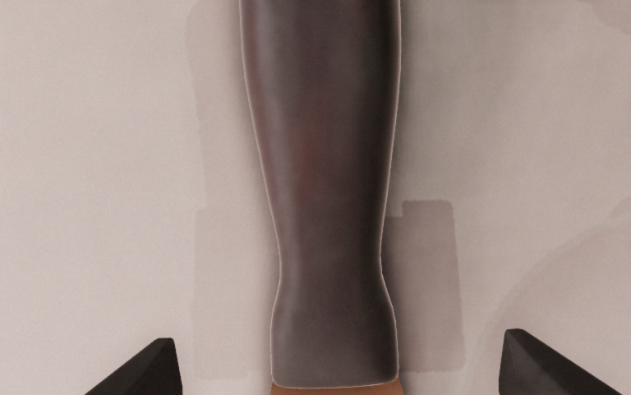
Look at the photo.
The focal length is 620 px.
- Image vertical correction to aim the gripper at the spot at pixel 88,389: down
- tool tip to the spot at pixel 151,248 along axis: 3.6 cm
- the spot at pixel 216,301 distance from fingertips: 4.4 cm
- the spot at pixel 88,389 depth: 14.9 cm
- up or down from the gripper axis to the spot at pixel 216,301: down
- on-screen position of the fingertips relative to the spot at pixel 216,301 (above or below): below
